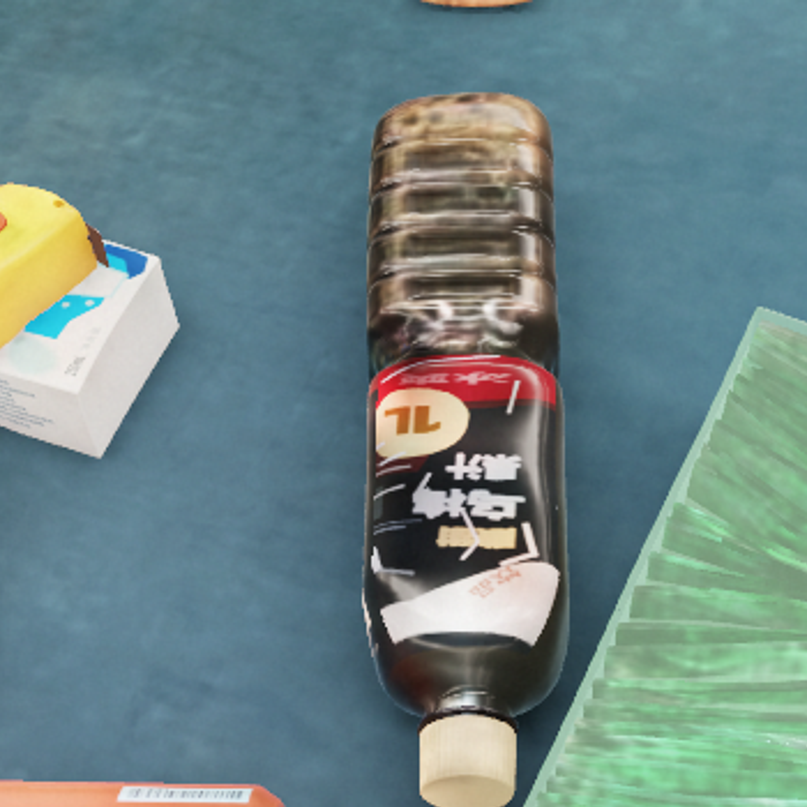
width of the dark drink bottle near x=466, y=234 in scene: 6.6 cm
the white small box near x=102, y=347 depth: 73.9 cm
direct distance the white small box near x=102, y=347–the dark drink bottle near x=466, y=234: 13.2 cm
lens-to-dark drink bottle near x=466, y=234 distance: 74.4 cm
